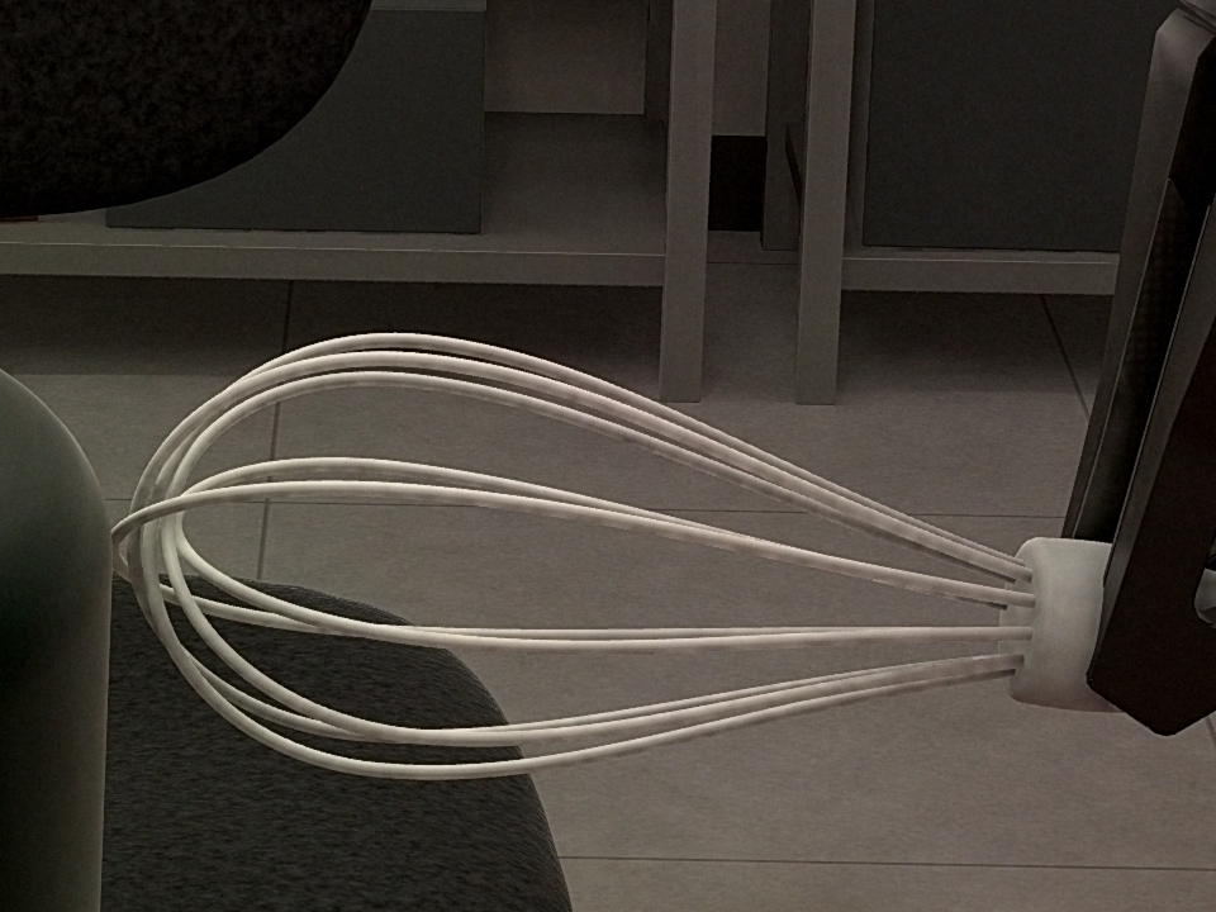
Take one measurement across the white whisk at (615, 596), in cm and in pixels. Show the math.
True size ≈ 4.6 cm
Endpoints: (599, 379), (627, 754)
Size in the image = √((627 − 599)² + (754 − 379)²) = 376 px
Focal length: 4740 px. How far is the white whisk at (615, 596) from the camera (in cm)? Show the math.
Distance = focal length × true size ÷ size in the image = 4740 × 4.6 ÷ 376 = 58.0 cm
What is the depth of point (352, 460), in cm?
59.2
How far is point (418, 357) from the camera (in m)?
0.55
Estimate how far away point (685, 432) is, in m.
0.56
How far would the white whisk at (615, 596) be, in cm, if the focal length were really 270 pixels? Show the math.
Distance = focal length × true size ÷ size in the image = 270 × 4.6 ÷ 376 = 3.3 cm
